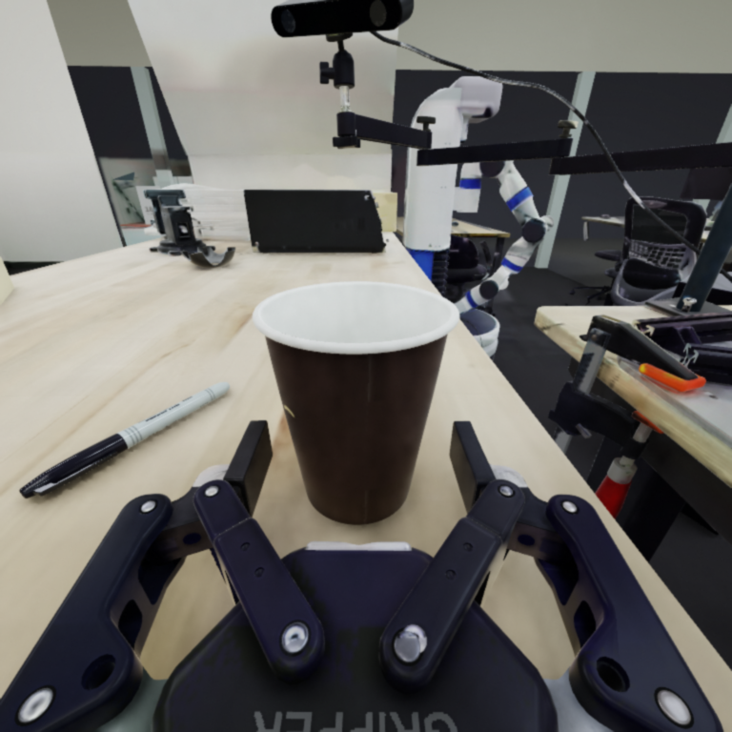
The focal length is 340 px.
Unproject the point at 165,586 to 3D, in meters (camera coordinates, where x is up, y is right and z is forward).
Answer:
(-0.071, -0.065, 0.110)

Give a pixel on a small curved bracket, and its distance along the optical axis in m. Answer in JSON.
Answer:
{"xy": [202, 257], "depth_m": 0.693}

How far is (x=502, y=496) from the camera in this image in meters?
0.112

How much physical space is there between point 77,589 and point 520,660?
10.8 cm

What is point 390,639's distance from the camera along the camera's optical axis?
7.3 cm

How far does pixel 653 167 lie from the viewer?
0.456 m

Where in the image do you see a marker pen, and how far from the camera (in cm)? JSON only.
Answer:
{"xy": [132, 433], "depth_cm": 22.4}

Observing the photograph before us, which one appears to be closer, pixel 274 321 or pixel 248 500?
pixel 248 500

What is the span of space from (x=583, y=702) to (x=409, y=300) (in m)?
0.153

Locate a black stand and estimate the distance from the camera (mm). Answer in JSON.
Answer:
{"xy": [170, 210], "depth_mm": 821}

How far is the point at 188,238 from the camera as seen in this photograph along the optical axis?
870mm

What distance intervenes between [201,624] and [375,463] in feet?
0.304

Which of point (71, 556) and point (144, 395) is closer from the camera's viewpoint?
point (71, 556)

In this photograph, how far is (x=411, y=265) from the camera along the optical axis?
768 millimetres

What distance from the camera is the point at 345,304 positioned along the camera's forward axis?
191 mm

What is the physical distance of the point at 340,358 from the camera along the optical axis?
118 millimetres

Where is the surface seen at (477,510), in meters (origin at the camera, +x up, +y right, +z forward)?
(-0.045, 0.035, 0.107)

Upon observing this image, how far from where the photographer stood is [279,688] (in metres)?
0.071

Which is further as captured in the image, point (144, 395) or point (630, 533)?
point (630, 533)

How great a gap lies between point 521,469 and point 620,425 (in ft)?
0.640

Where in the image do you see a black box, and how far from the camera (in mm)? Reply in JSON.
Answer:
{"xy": [317, 217], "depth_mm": 848}

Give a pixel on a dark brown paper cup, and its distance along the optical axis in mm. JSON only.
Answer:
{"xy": [358, 339], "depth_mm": 200}
